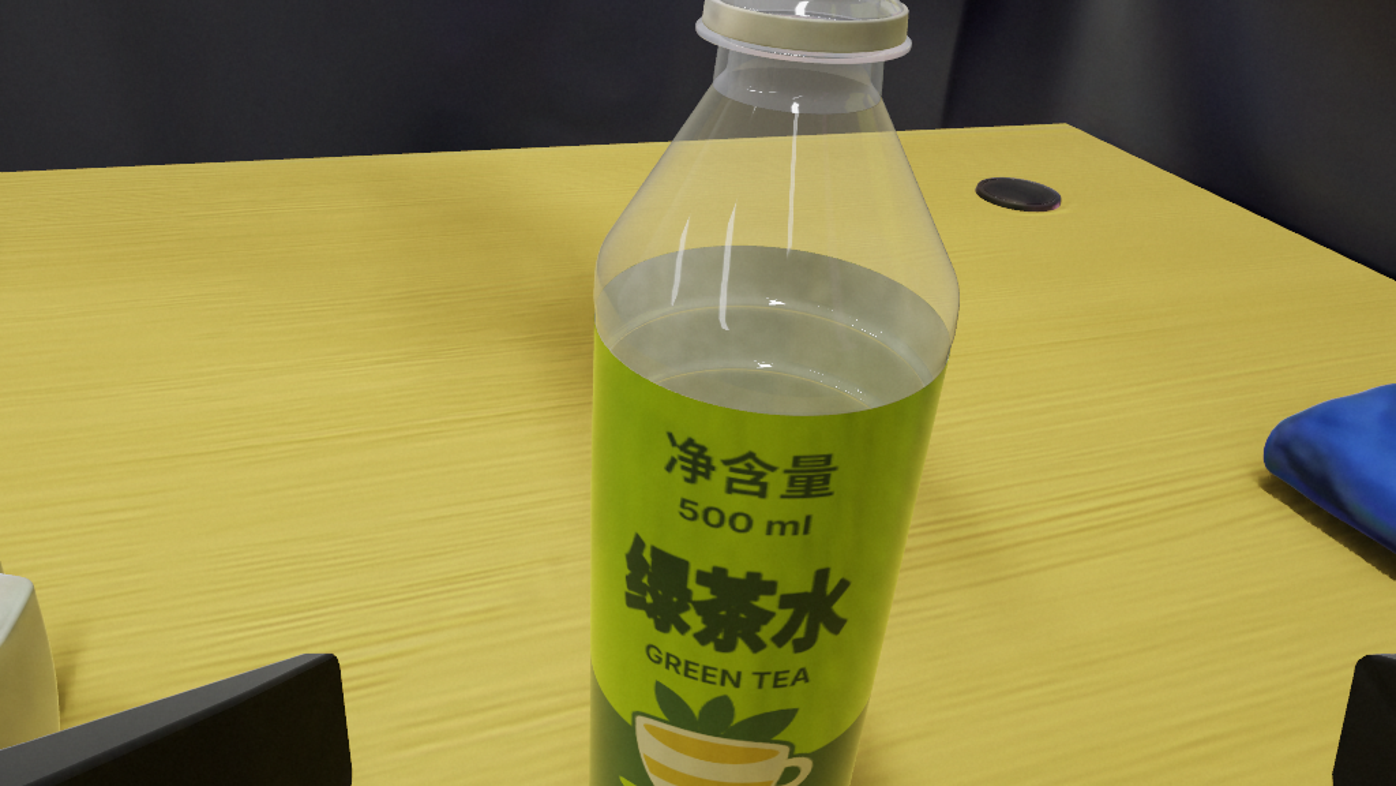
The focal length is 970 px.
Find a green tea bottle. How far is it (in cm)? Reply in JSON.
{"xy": [795, 440], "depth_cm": 15.0}
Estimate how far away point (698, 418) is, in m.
0.151
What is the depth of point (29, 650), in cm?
22.2
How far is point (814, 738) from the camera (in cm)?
19.3
